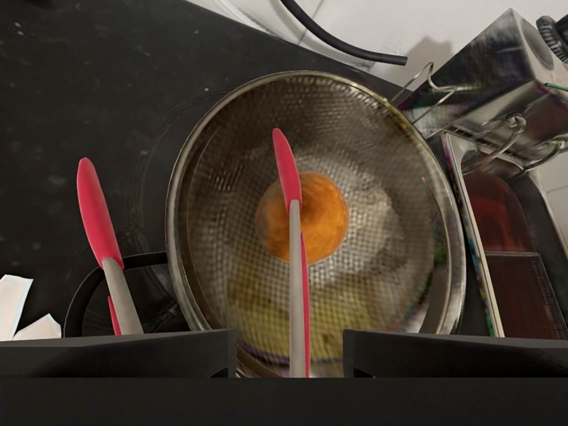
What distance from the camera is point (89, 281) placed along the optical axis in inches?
5.79

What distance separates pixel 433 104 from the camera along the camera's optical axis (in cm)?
31.6

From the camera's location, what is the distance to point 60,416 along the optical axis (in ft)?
0.06

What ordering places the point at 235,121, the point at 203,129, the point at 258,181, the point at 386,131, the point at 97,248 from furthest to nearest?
1. the point at 386,131
2. the point at 258,181
3. the point at 235,121
4. the point at 203,129
5. the point at 97,248

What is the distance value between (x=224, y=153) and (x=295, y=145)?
77mm

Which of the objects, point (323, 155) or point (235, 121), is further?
point (323, 155)

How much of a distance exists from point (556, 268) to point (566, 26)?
25.2 cm

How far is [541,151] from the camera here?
13.39 inches

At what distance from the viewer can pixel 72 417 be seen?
19 mm

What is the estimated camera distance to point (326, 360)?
208mm

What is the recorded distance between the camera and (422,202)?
0.28m

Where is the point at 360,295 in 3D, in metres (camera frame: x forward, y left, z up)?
(0.261, -0.073, -0.079)

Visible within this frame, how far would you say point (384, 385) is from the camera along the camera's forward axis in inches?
0.82

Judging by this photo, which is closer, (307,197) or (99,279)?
(99,279)

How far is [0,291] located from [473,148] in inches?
17.53

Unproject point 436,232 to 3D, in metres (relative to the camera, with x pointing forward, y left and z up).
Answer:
(0.270, -0.149, -0.019)

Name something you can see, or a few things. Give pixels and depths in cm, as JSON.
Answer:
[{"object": "metal pot", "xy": [442, 240], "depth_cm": 26.3}, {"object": "black cable", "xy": [307, 19], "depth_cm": 34.4}, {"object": "wire frying basket", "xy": [552, 298], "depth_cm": 30.3}]

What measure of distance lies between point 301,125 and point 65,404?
256 millimetres
